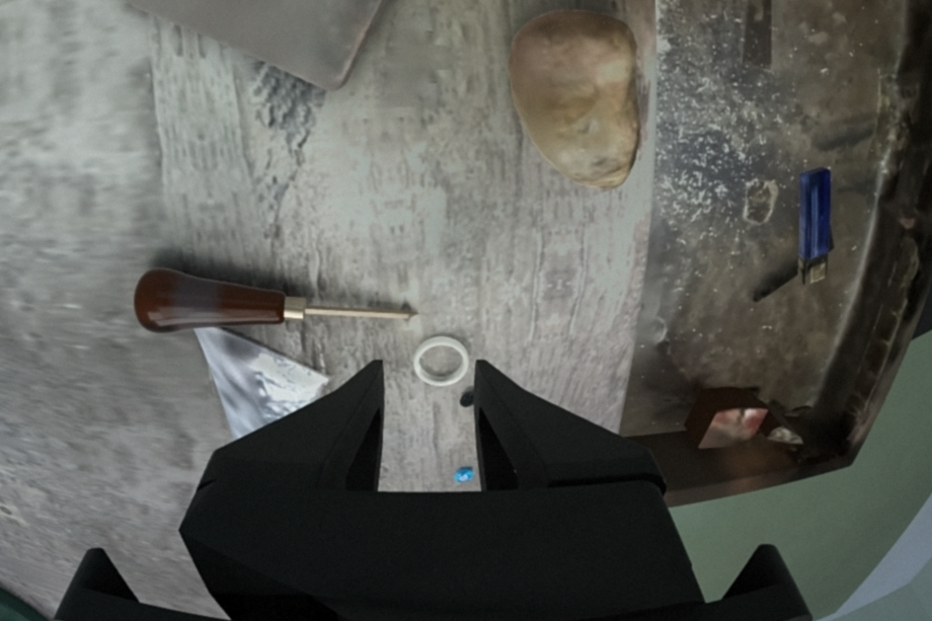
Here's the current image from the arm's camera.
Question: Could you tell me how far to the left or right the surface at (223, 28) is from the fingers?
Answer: left by 6.1 cm

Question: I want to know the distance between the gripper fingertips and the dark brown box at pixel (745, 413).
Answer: 28.7 cm

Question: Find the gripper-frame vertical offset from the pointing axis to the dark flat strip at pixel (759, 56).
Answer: up by 10.6 cm

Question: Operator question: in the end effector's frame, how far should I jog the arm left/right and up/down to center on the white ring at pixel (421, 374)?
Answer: left by 0.2 cm, down by 2.8 cm

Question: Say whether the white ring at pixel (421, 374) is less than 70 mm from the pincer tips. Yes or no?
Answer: yes

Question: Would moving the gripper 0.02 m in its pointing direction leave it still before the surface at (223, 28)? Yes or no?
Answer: yes

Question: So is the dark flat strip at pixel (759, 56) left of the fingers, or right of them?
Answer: right

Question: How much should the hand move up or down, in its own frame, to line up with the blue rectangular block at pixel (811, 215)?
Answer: up by 1.3 cm

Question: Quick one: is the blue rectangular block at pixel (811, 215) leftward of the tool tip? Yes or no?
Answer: no

